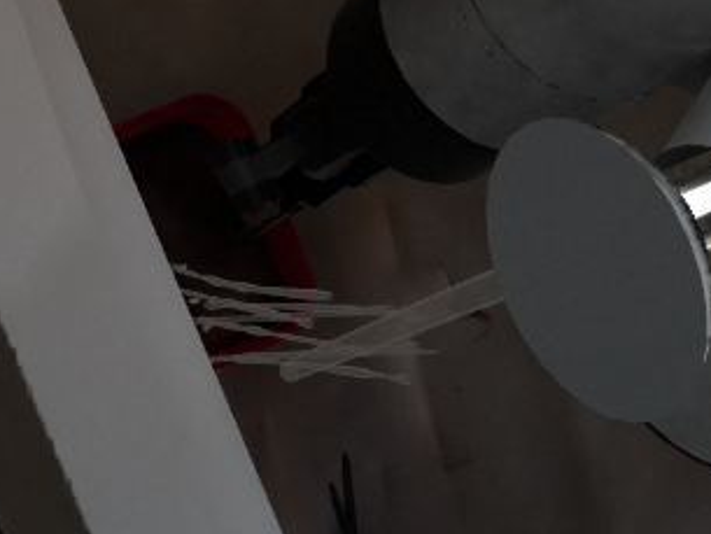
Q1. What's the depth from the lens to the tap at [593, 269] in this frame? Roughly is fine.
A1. 16 inches.

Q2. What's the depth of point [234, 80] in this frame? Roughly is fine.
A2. 39 inches.

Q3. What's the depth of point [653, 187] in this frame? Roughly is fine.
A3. 15 inches.

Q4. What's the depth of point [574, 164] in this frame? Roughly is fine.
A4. 16 inches.

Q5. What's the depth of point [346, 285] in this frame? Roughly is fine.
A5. 39 inches.

